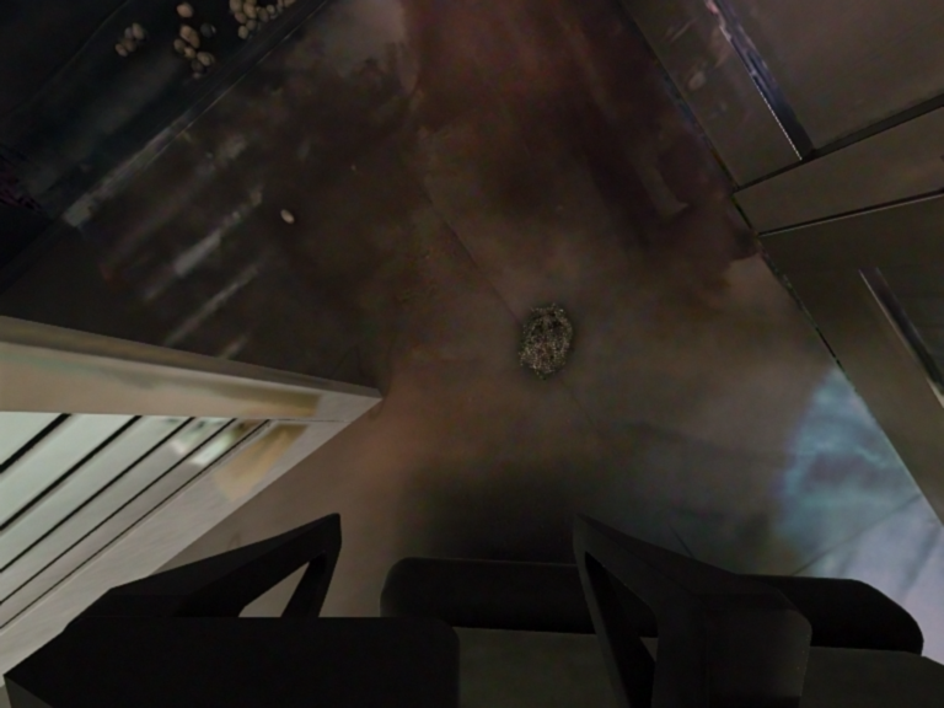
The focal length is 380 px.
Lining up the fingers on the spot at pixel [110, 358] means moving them 16 cm to the left and 6 cm up.
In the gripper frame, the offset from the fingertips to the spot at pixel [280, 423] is 16 cm to the left, 2 cm down and 17 cm forward.
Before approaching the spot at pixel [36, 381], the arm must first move 18 cm to the left and 5 cm up.
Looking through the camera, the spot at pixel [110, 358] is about 17 cm away.
